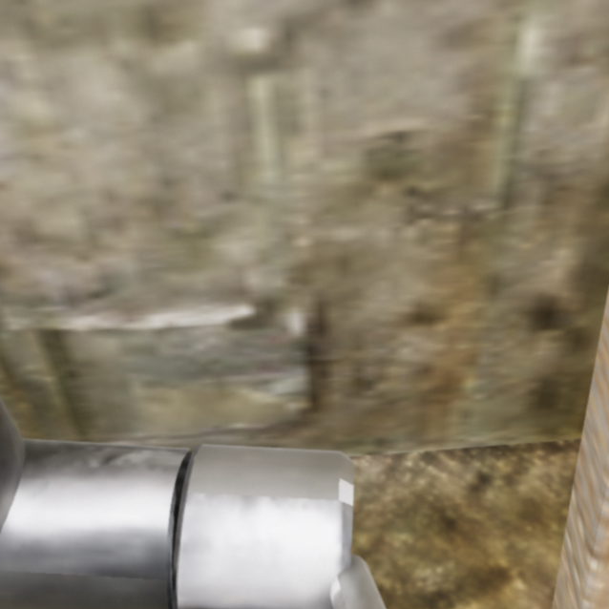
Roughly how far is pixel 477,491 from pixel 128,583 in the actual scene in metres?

0.125

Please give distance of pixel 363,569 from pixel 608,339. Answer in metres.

0.062

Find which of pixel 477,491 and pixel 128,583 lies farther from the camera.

pixel 477,491

